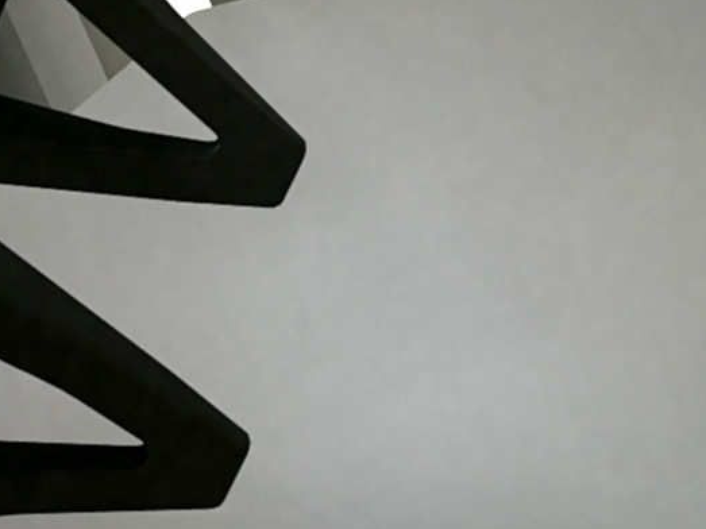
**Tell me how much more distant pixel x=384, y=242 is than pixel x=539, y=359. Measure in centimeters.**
13.7 cm

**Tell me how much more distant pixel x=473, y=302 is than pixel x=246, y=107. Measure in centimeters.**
33.8 cm

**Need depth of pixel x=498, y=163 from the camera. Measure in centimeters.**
105.0 cm

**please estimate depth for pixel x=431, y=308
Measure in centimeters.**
95.6 cm

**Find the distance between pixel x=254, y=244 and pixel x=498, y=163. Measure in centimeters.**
8.2 cm

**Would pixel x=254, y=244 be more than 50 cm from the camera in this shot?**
Yes

